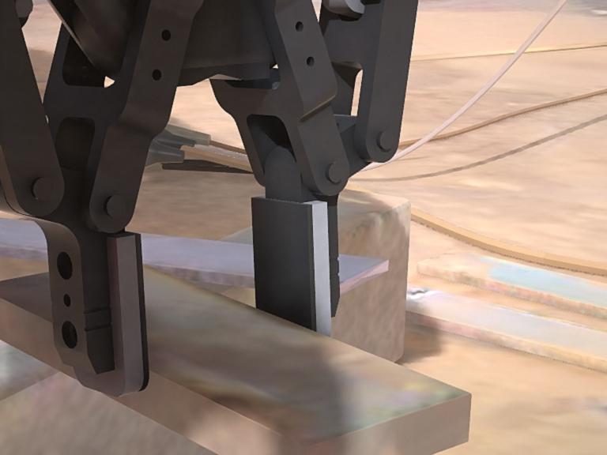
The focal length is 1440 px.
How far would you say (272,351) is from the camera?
0.34 m

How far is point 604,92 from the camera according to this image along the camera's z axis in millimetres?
1699

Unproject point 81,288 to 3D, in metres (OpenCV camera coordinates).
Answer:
(-0.049, 0.014, 0.321)

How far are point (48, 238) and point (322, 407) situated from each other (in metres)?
0.07

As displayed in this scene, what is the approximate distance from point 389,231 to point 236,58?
43.2 cm

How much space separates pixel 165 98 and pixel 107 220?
3.0 cm

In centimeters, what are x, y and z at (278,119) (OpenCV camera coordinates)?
(-0.6, -2.8, 37.2)

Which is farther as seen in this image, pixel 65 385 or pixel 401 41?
pixel 65 385

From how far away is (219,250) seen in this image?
0.65 m

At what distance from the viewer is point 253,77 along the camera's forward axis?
0.34 metres

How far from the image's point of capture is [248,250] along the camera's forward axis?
2.125 ft

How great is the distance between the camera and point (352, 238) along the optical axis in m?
0.72

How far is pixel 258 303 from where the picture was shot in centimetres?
37.7

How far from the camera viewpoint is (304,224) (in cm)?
35.9

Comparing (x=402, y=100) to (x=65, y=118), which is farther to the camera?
(x=402, y=100)

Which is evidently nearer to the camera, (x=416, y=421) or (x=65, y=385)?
(x=416, y=421)

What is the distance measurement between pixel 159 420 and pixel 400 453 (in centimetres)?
5.7
